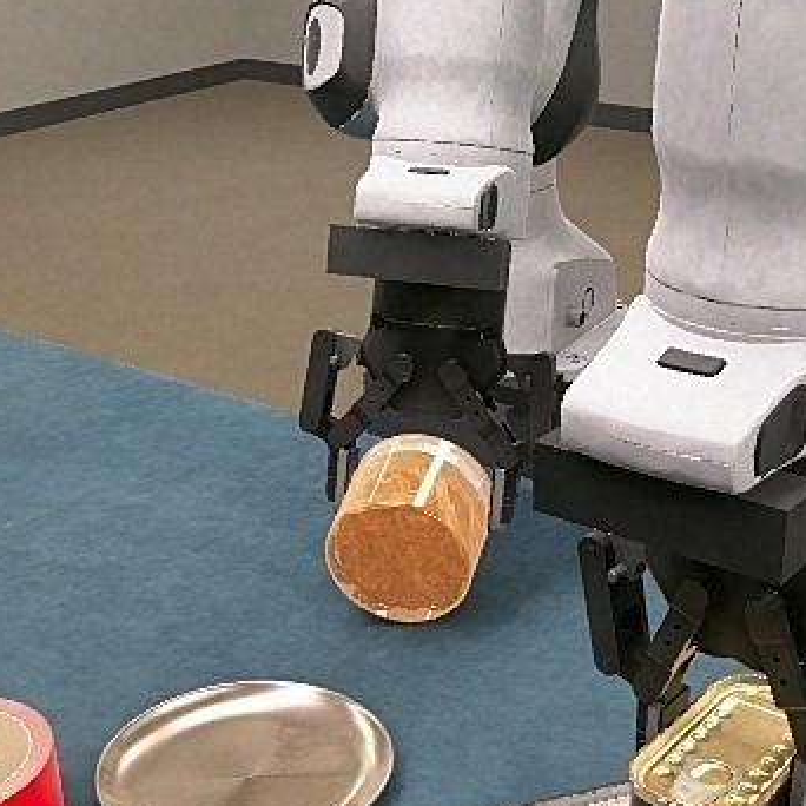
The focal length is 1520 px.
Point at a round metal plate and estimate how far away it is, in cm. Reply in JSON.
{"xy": [272, 774], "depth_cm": 73.3}
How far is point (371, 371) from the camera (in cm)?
85.7
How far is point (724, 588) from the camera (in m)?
0.554
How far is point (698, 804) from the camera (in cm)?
55.9
